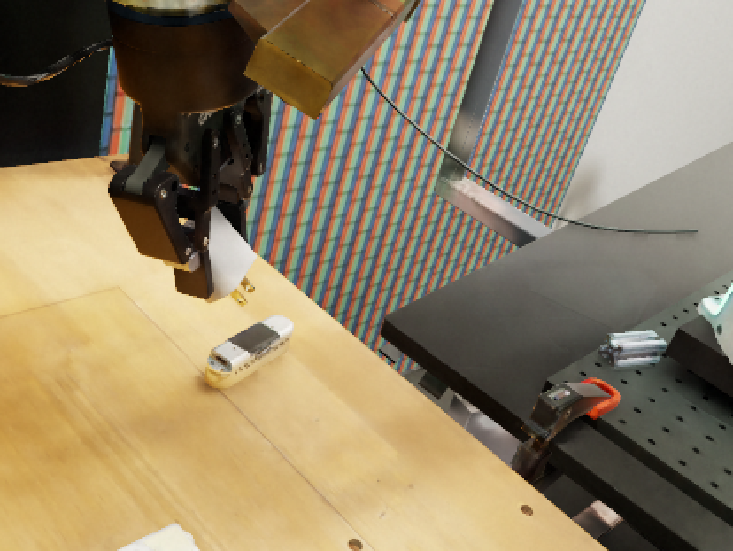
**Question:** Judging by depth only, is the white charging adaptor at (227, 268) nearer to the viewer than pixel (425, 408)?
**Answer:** Yes.

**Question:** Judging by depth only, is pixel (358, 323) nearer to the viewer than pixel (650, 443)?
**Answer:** No.

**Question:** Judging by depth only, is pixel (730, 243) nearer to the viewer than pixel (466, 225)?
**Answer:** Yes.

